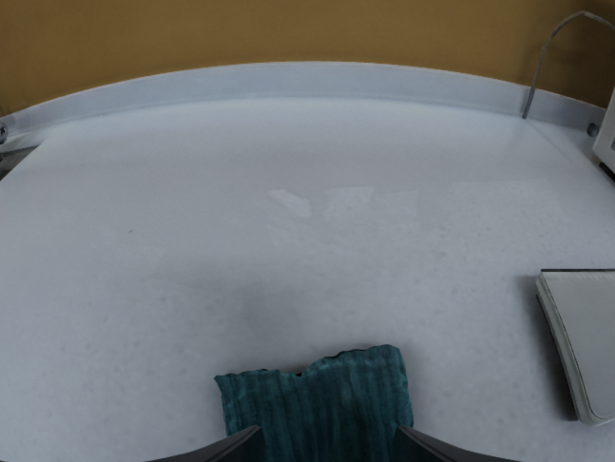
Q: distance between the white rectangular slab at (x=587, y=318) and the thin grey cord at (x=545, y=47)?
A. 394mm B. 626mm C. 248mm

A.

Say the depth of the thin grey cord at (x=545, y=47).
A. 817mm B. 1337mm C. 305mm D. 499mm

C.

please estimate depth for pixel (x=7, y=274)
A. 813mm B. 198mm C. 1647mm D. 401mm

B.

